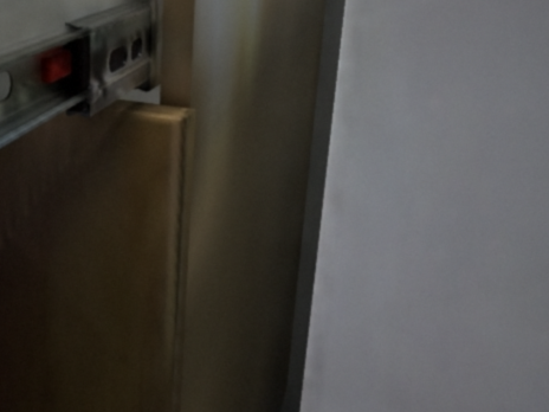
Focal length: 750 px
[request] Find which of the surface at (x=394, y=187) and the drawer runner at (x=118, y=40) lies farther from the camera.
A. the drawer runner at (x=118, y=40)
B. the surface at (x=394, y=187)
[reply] A
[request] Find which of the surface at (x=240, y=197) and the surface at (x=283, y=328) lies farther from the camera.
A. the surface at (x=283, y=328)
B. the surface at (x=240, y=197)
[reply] A
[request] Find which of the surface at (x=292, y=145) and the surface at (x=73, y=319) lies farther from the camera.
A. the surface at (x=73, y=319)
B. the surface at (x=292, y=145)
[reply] B
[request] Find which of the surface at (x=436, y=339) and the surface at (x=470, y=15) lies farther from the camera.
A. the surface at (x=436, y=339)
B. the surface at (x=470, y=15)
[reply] A
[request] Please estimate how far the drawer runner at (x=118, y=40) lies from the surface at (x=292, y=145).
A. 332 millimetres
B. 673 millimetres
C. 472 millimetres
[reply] C
